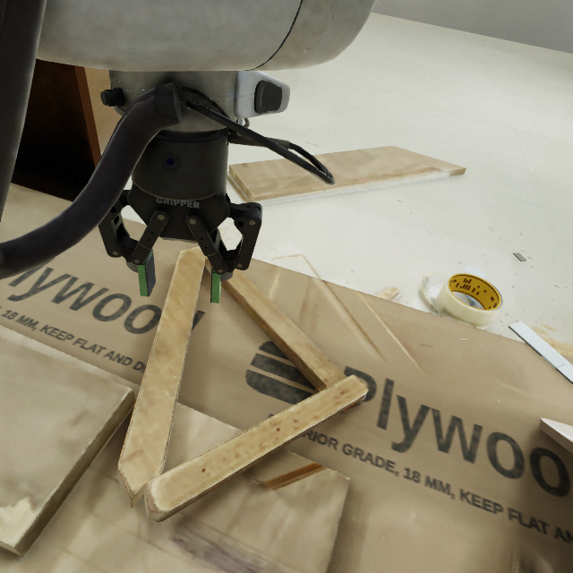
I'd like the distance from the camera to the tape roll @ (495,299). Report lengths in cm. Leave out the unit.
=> 60.2
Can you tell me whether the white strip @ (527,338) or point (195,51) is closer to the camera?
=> point (195,51)
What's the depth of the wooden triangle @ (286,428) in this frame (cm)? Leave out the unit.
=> 34.1
